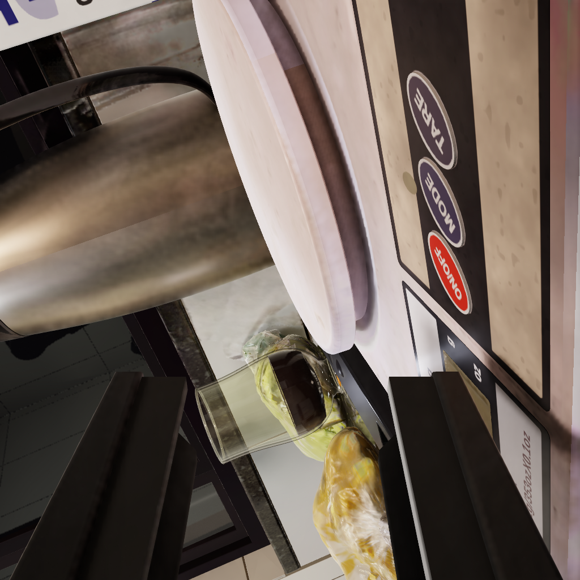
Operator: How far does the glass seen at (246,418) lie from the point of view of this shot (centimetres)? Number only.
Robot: 41.4
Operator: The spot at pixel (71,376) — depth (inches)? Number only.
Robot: 24.8
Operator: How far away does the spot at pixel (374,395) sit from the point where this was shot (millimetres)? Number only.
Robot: 265
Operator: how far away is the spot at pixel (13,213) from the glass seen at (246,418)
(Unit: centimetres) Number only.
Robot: 20.9
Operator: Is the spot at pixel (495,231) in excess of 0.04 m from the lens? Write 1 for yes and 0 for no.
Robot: 1
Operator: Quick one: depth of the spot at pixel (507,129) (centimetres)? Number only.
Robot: 7.5
